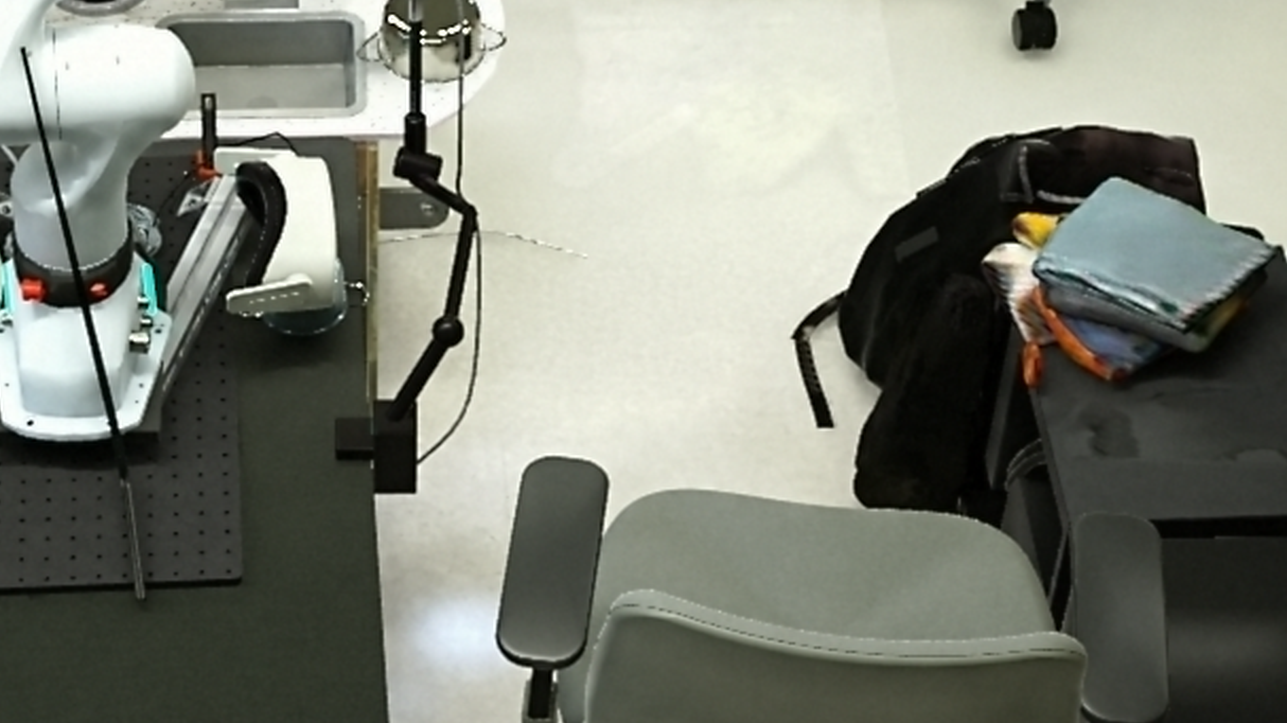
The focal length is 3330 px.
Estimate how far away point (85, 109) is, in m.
3.11
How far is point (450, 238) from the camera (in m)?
4.57
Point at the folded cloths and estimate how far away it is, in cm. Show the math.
Location: (1126, 274)
Opposite edges: (1013, 322), (1239, 231)
Apparent size = sqrt((1239 - 1013)^2 + (322 - 231)^2) = 244 px
Actual size ≈ 27.6 cm
Distance = focal length * actual size / apparent size = 3330 * 27.6 / 244 = 376.7 cm
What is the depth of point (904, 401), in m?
4.08
